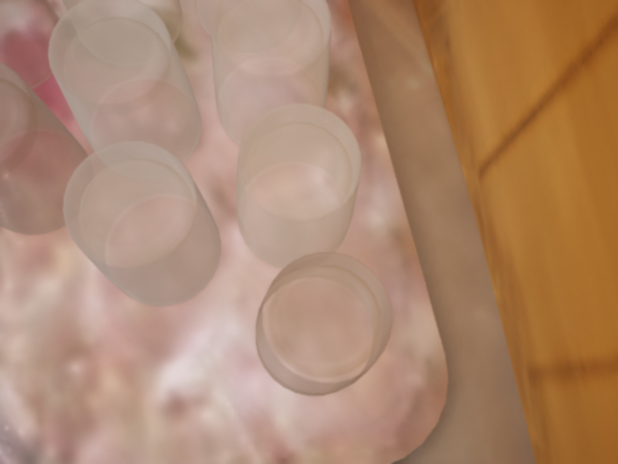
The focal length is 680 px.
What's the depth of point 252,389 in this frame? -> 336 mm
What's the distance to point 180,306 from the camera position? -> 344 mm
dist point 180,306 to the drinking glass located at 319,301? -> 107 mm
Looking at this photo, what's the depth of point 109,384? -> 333 mm
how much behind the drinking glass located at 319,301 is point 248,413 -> 70 mm
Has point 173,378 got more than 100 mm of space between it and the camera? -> Yes
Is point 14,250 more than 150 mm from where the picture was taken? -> Yes
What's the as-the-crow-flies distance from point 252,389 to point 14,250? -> 140 mm
